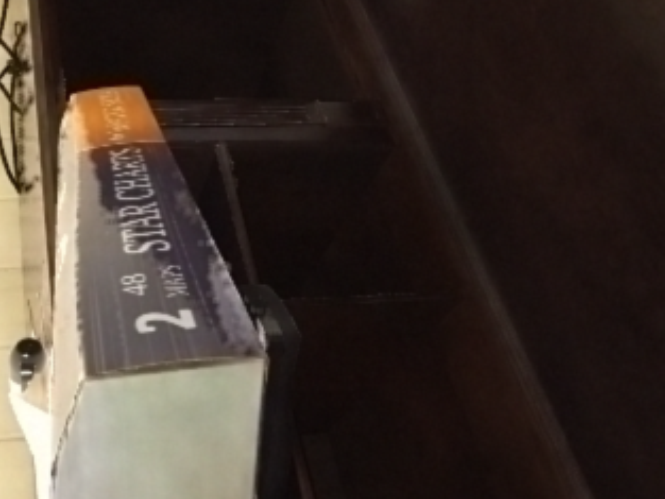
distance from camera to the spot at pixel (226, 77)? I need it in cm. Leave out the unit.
76.8

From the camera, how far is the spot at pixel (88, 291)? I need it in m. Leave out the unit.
0.130

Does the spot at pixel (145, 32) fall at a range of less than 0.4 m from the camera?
no

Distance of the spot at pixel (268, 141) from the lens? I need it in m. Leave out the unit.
0.534

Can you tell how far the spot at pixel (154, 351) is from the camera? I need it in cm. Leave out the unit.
11.3

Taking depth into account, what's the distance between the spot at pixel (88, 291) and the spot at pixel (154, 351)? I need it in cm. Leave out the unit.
2.4

